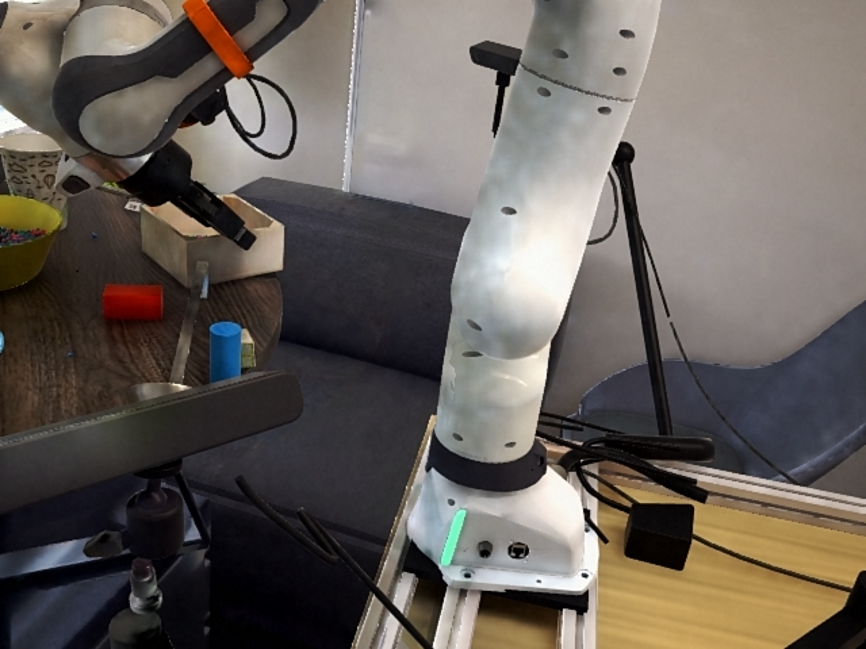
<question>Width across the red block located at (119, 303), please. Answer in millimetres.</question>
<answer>Approximately 37 millimetres.</answer>
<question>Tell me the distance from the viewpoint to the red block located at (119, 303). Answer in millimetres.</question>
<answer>Approximately 897 millimetres.</answer>
